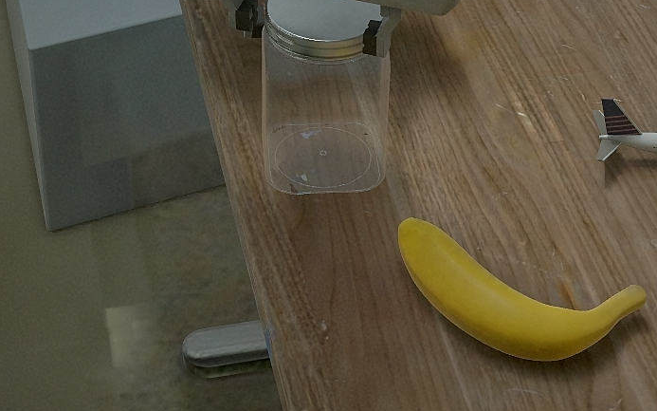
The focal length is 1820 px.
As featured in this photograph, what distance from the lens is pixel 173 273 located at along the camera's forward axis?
2500 mm

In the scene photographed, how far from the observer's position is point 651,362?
1161mm

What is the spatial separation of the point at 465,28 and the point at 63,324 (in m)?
1.12

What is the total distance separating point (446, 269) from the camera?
3.844ft

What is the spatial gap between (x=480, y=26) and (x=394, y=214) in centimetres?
24.2

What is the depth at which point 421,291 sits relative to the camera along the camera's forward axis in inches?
46.98

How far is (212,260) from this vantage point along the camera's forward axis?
8.276ft

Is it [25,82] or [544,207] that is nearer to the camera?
[544,207]

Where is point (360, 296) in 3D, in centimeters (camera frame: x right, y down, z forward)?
(2.1, 6.0, 120.2)

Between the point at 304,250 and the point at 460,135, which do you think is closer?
the point at 304,250

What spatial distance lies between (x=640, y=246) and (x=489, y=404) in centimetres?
18.8

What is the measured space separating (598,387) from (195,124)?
146.9 centimetres

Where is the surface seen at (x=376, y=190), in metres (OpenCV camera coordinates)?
(0.034, -0.011, 1.285)

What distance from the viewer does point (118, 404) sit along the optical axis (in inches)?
91.03

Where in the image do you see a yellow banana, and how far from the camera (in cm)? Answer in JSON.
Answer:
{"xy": [442, 256], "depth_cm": 117.8}

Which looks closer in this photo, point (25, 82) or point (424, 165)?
point (424, 165)

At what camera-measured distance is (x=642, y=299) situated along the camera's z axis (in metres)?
1.18

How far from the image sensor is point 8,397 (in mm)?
2319
